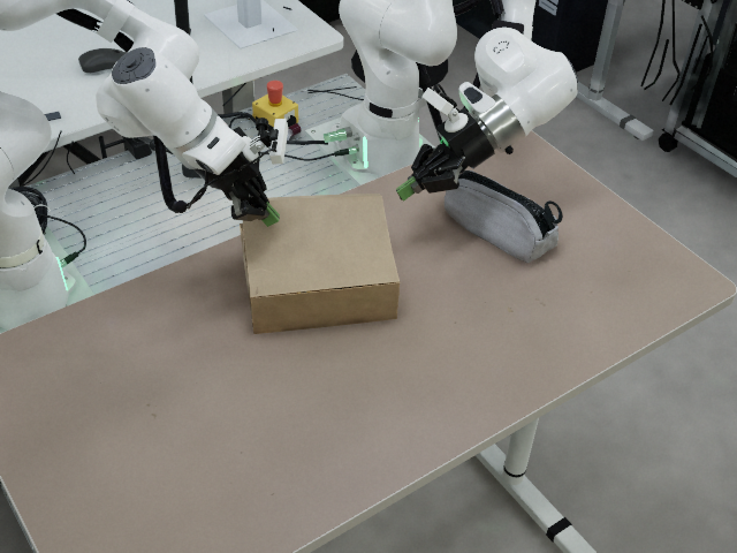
Query: does the spot at pixel (46,44) sit closer to the lens than the spot at pixel (381,264) does
[a] Yes [b] No
Result: b
Query: Work out how far the brown cardboard box near (343,225) is from the camera's viewpoint.
[a] 5.4 feet [b] 1.7 feet [c] 3.0 feet
Result: a
Query: camera to the spot at pixel (546,464) distance pls
[a] 8.2 feet [b] 14.3 feet
Result: a
Query: Compare the depth of the grey zipper pouch near (514,221) and the spot at pixel (96,515); which is closer to the camera?
[a] the spot at pixel (96,515) [b] the grey zipper pouch near (514,221)
Result: a
Query: depth from camera for the spot at pixel (726,508)
[a] 14.0 feet [b] 7.9 feet
Result: b
Query: I'm trying to tell which is farther from the camera, the spot at pixel (260,451) or the spot at pixel (352,142).
[a] the spot at pixel (352,142) [b] the spot at pixel (260,451)
Result: a
Query: How long would a straight line from the spot at pixel (260,451) to the brown cardboard box near (343,225) be?
[a] 2.9 feet [b] 1.4 feet
Result: b
